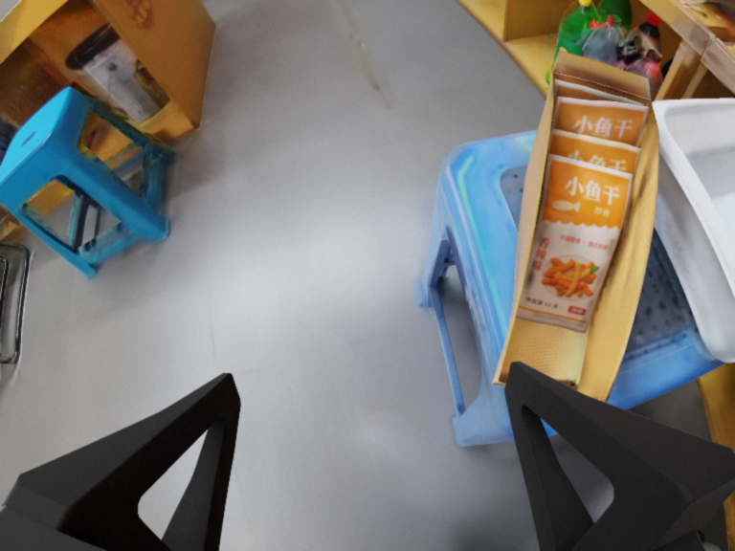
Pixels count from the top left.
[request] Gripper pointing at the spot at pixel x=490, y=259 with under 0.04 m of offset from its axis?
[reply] no
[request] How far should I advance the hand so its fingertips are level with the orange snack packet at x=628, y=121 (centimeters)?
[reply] approximately 11.7 cm
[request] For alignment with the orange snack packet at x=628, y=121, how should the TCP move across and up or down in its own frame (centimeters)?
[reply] right: 16.5 cm, then up: 9.0 cm
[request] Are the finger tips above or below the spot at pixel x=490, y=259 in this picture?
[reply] below
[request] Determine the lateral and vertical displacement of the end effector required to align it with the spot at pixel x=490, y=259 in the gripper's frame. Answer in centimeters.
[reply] right: 9.8 cm, then down: 3.1 cm
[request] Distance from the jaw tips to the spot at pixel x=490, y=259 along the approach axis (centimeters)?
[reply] approximately 17.4 cm
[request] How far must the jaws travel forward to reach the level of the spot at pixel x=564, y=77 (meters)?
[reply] approximately 0.138 m
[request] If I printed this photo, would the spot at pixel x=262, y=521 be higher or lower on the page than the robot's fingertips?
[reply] lower
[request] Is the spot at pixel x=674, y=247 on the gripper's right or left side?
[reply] right
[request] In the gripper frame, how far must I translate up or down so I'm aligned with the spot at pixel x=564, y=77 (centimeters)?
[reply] up: 11.2 cm
